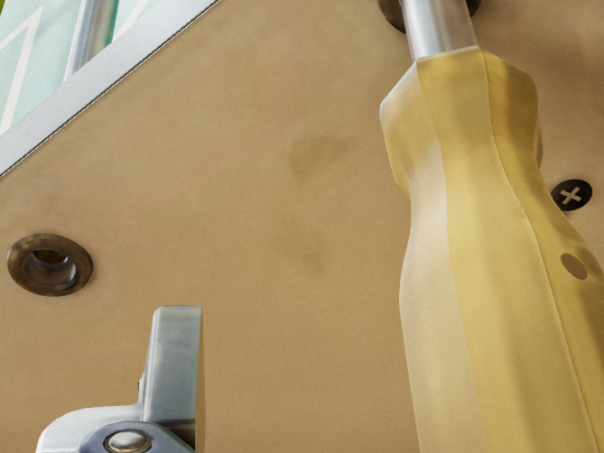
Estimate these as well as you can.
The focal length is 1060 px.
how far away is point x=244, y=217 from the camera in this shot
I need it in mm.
328 mm
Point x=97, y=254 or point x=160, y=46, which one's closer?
point x=160, y=46
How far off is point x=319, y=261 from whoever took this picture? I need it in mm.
341 mm
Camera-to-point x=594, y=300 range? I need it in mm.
176 mm
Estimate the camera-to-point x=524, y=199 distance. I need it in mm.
192 mm
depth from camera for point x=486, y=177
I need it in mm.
199 mm
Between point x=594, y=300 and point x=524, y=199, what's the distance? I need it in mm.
25 mm
